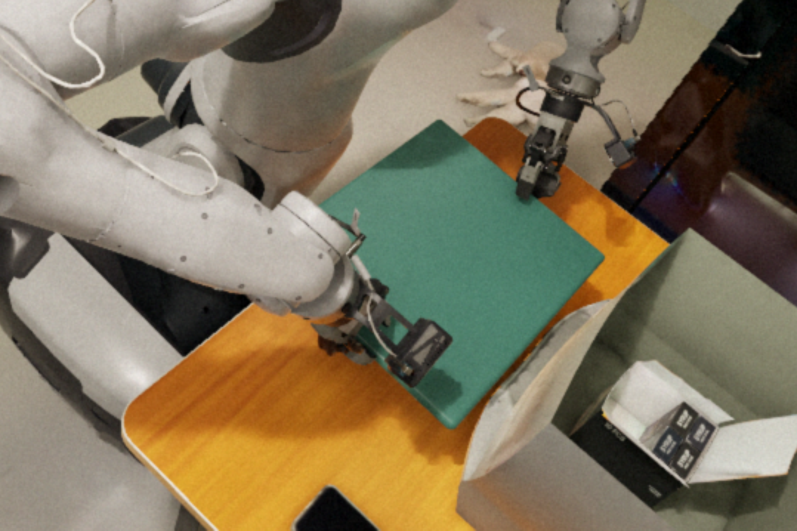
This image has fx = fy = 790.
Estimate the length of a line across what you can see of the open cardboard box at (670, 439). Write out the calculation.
True size ≈ 23.3 cm
Opposite edges: (587, 409), (770, 476)
Apparent size = √((770 - 587)² + (476 - 409)²) = 195 px
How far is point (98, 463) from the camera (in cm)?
170.3
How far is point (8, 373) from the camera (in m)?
1.769
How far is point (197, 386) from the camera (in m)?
1.023
